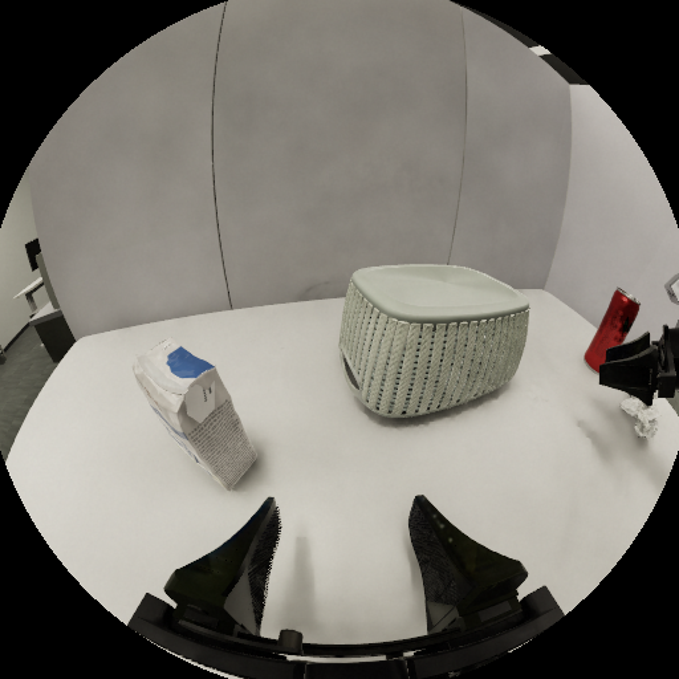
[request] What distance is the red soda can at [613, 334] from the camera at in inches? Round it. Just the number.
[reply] 8
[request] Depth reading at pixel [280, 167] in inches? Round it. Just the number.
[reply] 11
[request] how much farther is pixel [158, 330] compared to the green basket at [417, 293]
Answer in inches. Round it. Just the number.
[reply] 5
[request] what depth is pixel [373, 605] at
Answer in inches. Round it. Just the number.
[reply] 4
